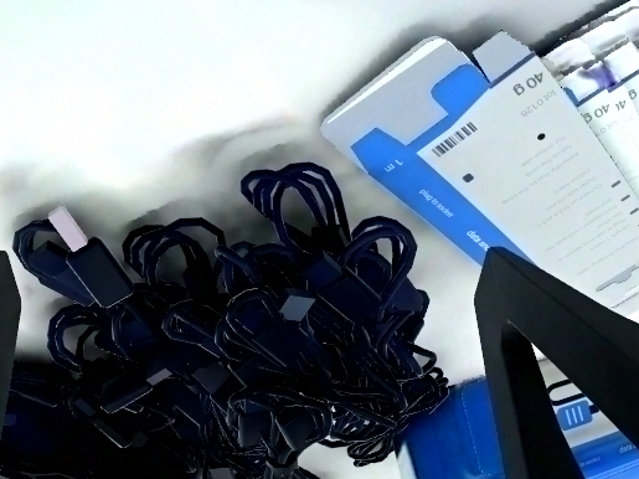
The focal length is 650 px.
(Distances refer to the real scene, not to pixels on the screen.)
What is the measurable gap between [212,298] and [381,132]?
10.4cm

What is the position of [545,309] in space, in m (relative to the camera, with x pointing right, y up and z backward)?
(0.035, -0.011, -0.096)

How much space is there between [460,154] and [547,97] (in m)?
0.043

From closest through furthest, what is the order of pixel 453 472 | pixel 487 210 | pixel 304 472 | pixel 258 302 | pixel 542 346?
pixel 542 346
pixel 258 302
pixel 487 210
pixel 304 472
pixel 453 472

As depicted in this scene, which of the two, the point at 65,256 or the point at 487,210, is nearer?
the point at 65,256

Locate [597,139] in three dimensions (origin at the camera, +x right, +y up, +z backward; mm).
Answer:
(120, 42, -261)

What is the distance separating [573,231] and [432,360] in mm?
94

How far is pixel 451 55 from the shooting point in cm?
22.6

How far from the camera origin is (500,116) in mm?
247

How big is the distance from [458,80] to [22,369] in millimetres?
245

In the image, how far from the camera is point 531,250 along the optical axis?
31.0 cm

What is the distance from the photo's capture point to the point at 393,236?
0.265m

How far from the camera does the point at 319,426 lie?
0.889 feet

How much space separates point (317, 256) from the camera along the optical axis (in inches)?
9.83

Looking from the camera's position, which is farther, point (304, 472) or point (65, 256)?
point (304, 472)

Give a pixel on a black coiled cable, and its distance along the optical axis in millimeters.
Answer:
(288,436), 268 millimeters

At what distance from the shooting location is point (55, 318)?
279 millimetres

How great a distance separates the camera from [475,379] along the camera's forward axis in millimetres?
405
